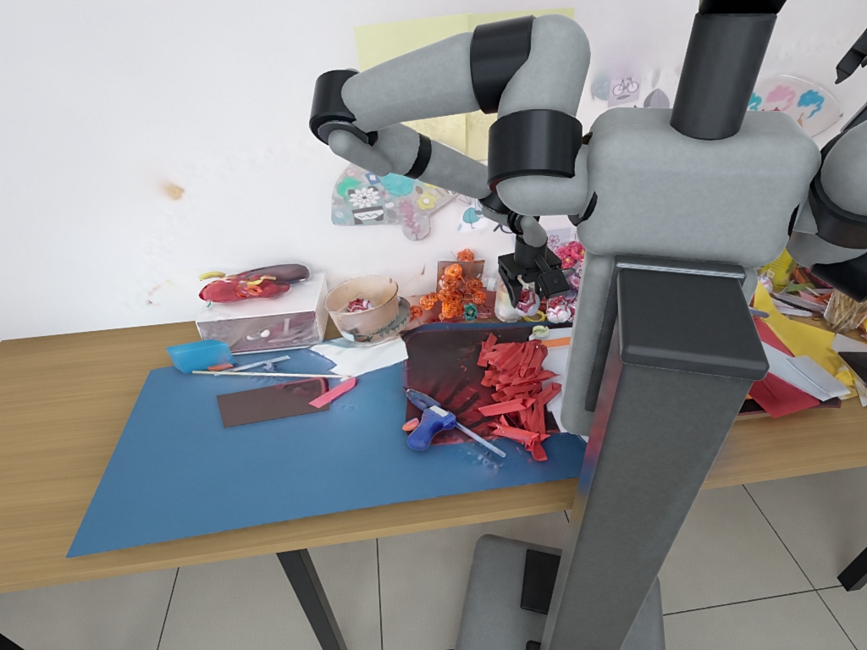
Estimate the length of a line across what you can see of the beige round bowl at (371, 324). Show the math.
Real size ≈ 15.6 cm
Edge pixels: (324, 305), (397, 305)
Size in the image = 397 - 324 = 73 px
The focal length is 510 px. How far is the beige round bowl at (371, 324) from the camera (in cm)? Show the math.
Depth = focal length · real size / size in the image = 510 · 15.6 / 73 = 109.0 cm
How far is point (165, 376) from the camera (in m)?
1.08
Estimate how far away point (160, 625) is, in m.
1.42
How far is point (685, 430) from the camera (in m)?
0.46
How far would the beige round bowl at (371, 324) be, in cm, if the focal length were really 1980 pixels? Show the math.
Depth = focal length · real size / size in the image = 1980 · 15.6 / 73 = 423.1 cm
